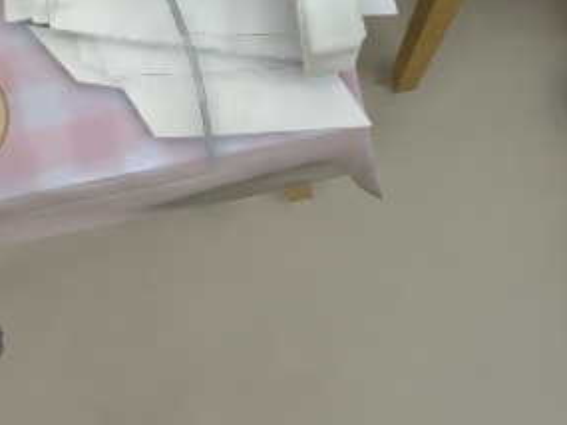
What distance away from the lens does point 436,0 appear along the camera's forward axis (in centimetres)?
67.4

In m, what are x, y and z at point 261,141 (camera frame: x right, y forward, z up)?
(-0.013, 0.338, 0.042)

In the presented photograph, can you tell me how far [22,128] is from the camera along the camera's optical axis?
0.35 metres

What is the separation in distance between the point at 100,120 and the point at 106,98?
1.4 cm

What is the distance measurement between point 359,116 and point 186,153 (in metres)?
0.10

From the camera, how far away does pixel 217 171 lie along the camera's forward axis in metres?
0.38

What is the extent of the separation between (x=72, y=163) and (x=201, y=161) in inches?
2.98

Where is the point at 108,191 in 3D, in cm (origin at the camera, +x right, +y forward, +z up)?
(-11.5, 38.0, 1.4)

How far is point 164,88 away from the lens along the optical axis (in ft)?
1.10

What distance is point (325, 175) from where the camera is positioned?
18.91 inches

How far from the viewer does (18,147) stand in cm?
34.7

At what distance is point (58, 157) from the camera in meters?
0.34

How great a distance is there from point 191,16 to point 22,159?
13.2 centimetres

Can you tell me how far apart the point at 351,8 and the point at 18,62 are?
208 millimetres

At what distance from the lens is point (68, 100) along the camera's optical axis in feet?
1.14

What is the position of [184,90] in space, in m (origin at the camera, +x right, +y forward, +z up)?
(-0.058, 0.336, 0.072)

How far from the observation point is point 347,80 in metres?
0.34

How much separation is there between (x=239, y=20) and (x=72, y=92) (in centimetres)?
11.0
